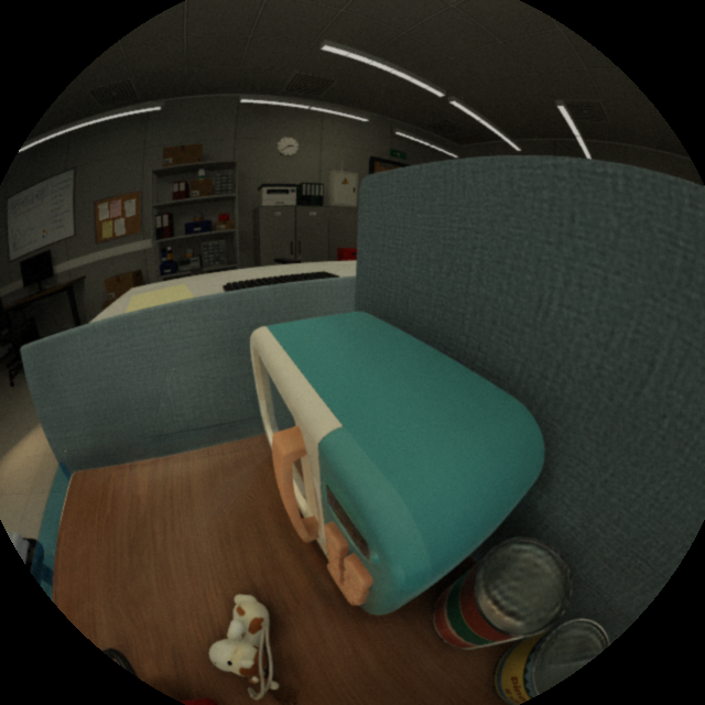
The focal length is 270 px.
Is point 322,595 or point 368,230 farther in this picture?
point 368,230

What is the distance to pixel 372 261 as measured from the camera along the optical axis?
25.5cm

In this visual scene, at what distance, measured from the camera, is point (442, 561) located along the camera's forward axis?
0.070 meters

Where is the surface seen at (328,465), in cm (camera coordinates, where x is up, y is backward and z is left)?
(-4.3, -9.7, 0.9)

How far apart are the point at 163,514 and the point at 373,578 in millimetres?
219

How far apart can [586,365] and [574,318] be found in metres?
0.024

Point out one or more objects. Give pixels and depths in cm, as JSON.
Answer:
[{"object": "teal toy microwave", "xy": [445, 479], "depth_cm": 8.4}, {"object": "white brown toy", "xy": [240, 632], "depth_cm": 9.0}]

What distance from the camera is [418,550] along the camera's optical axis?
0.223 ft

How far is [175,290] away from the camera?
73.8cm

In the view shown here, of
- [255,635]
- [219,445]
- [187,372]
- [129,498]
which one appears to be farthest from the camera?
[187,372]

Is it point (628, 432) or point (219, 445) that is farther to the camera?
point (219, 445)

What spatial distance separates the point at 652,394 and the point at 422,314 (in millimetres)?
172

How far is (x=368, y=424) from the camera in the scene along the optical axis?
107 millimetres

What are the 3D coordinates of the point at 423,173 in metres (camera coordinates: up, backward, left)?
(0.136, -0.168, -0.054)

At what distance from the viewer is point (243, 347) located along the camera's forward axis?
33.3cm

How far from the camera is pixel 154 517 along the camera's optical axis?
0.173 metres

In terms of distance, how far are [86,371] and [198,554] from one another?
26.2cm

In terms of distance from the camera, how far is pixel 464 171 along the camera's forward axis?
13.8 cm
